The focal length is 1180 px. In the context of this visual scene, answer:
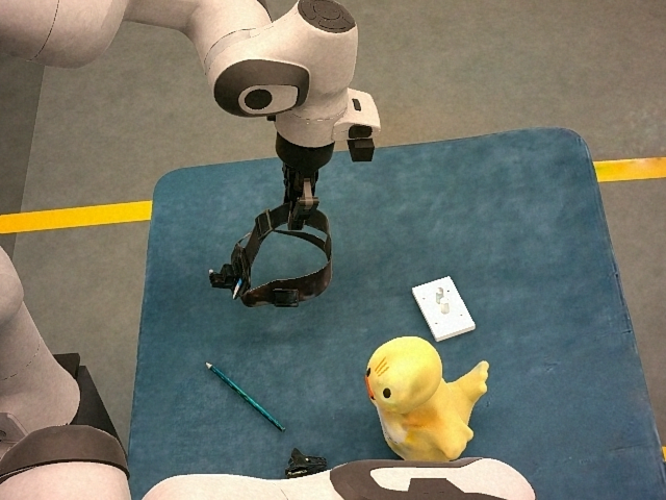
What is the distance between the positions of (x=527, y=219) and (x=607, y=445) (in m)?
0.416

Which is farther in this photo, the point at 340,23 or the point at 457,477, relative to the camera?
the point at 340,23

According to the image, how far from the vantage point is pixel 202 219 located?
75.21 inches

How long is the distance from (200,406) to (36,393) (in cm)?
22.6

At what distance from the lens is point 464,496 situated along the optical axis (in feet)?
3.556

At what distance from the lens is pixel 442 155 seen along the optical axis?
1944 millimetres

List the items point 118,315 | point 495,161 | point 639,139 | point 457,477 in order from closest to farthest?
point 457,477 → point 495,161 → point 118,315 → point 639,139

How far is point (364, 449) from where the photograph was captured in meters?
1.594

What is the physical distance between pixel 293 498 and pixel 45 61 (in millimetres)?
544

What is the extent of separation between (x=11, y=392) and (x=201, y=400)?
0.263 metres

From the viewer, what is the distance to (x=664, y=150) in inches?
116.07

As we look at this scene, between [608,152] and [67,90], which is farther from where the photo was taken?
[67,90]

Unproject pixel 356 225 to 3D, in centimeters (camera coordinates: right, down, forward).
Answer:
(3.7, -3.9, 186.4)

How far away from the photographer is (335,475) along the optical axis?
1.026 metres

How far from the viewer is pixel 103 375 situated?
8.799 ft

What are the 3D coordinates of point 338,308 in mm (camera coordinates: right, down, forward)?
(9, 88, 1758)

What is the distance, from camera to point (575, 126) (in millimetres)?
3039
